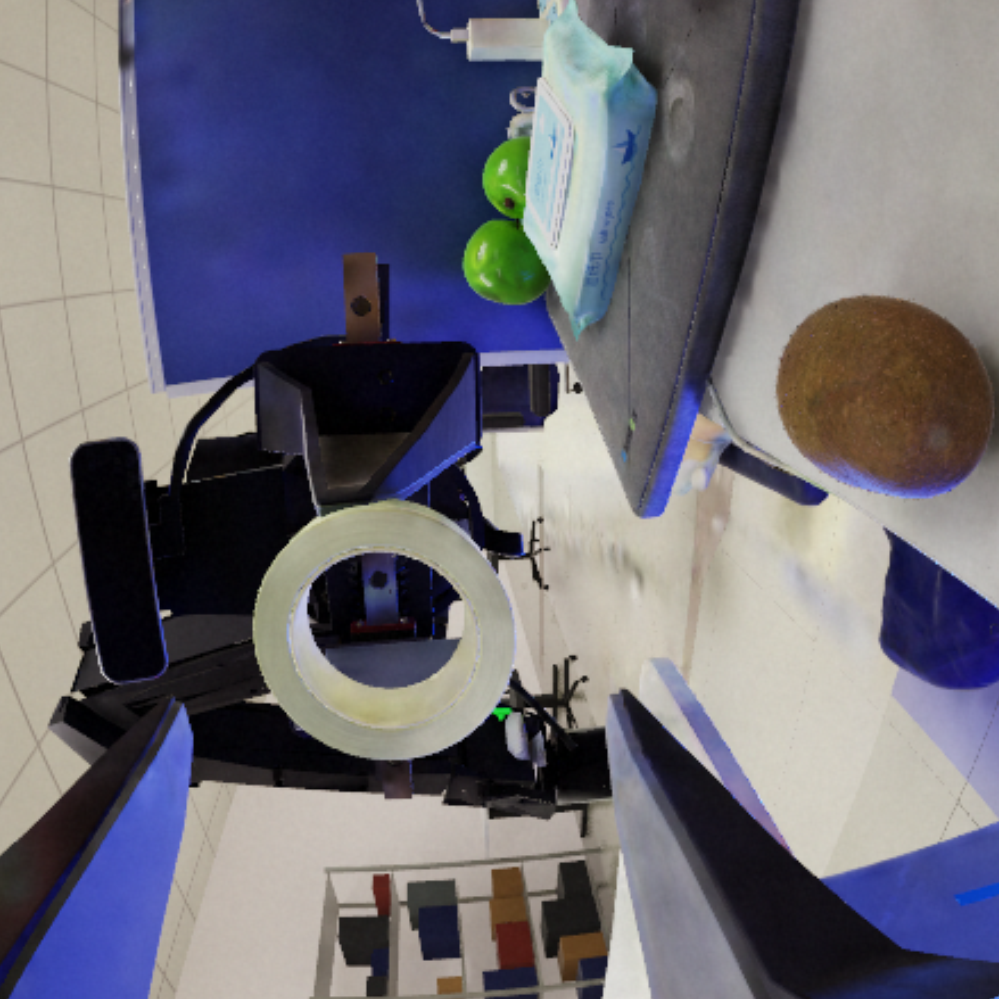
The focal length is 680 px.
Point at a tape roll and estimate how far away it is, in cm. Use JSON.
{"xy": [488, 640], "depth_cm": 11.5}
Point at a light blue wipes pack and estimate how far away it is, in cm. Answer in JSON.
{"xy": [601, 112], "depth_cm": 30.5}
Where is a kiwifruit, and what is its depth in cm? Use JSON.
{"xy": [909, 397], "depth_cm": 13.7}
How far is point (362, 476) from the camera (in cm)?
13.3
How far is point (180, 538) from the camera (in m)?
0.206
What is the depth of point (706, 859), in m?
0.071
